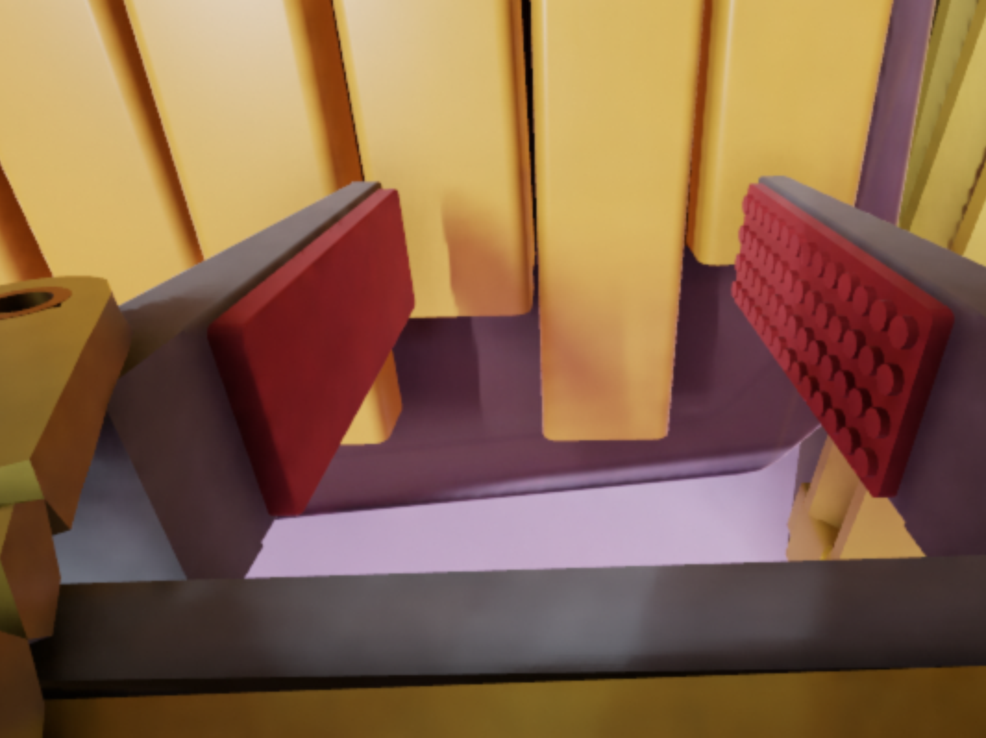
Question: Estimate the left/right move needed to align the gripper with the loose yellow post at (594, 132). (in m)
Answer: Right: 0.005 m.

Question: Along the gripper frame's vertical axis, how far is the loose yellow post at (594, 132) from where the gripper points? (in m)
Answer: Up: 0.016 m.

Question: Relative to my gripper, is the spot at (949, 115) on the left or the right?
Answer: Right.

Question: How far do I shift left or right to line up with the spot at (337, 4)? (in m)
Answer: Left: 0.041 m.

Question: to point at the spot at (689, 132) how must the gripper move in left right and up down
(in m)
Answer: Right: 0.024 m, up: 0.016 m.

Question: Going 0.03 m along the direction the fingers point: short of the loose yellow post at (594, 132) still?
Answer: Nope.

